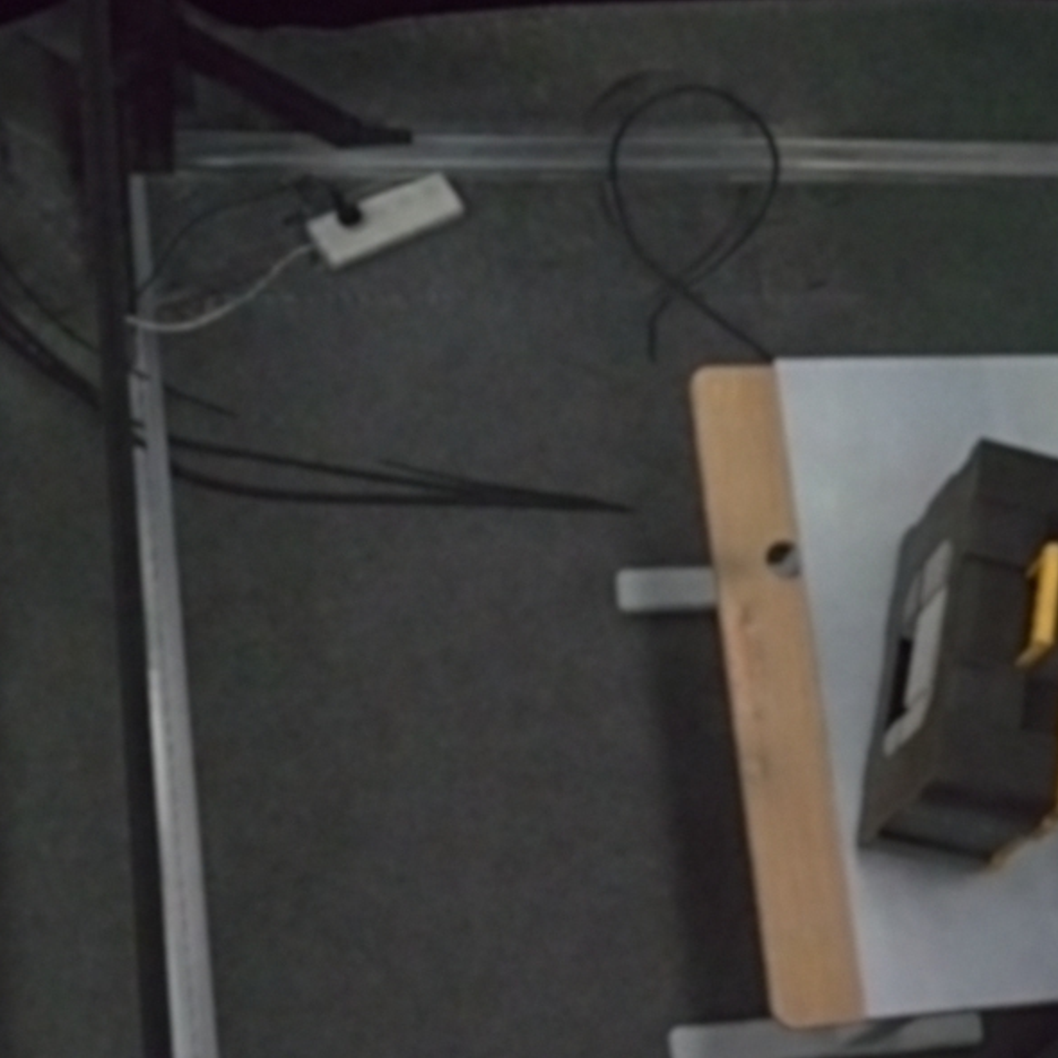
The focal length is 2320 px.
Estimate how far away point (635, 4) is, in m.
3.618
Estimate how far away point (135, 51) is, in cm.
298.6
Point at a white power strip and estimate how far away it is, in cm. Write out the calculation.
Pixel: (370, 230)
Endpoints: (310, 239), (446, 183)
Apparent span = sqrt((446 - 310)**2 + (239 - 183)**2) = 147 px
Actual span ~ 22.1 cm
Depth = focal length * actual span / apparent span = 2320 * 22.1 / 147 = 348.8 cm
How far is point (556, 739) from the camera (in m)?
3.239
